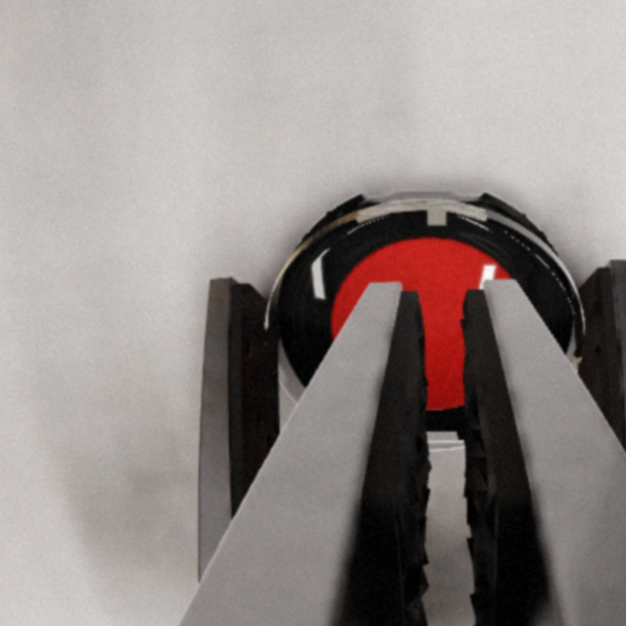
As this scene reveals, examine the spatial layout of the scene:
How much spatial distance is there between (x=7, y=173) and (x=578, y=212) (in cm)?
12.2

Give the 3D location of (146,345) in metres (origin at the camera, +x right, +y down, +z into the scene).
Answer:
(-0.039, 0.007, 0.144)

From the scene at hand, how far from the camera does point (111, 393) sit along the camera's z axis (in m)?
0.15

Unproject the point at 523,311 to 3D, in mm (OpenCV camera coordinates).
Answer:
(21, -1, 59)

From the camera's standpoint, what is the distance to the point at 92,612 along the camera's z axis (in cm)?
20.1

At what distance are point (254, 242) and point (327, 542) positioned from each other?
10.3cm

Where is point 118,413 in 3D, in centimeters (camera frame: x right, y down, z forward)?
(-5.1, 2.4, 15.4)

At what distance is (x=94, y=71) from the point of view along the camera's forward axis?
4.58 inches

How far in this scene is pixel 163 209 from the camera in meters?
0.13

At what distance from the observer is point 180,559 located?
0.18 m

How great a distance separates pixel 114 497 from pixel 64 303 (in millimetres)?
62

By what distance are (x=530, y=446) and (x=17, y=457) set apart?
0.17m

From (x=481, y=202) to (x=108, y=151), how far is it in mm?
76

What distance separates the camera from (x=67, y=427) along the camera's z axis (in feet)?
0.53

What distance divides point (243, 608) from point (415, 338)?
0.04 meters

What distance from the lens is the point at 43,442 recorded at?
6.46 inches

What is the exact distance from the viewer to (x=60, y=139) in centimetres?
12.4

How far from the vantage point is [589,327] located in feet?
0.34
